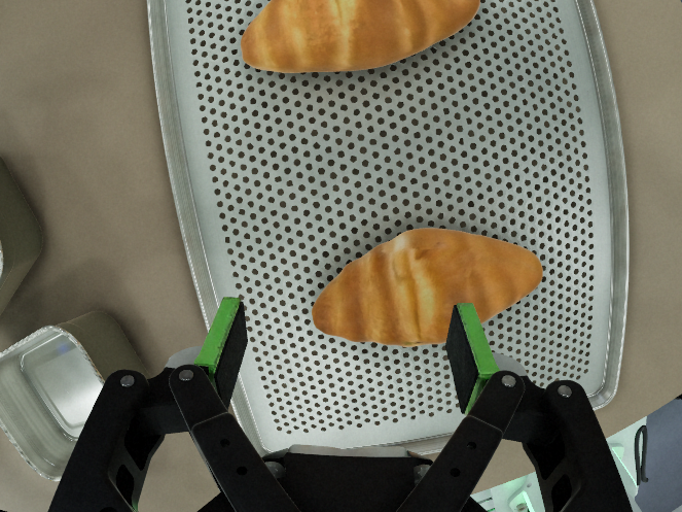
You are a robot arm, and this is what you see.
* **the brown bread at (416, 262) left-right offset from the gripper axis (mm; count right as positive):** +37
* **the spot at (134, 288) left or right of hand:** left
* **Euclidean distance to the spot at (35, 210) from fingertips (mm):** 282
* **the brown bread at (416, 262) along-axis offset from the jaw tips (mm):** 50
* **the spot at (134, 288) distance from lens (mm):** 266
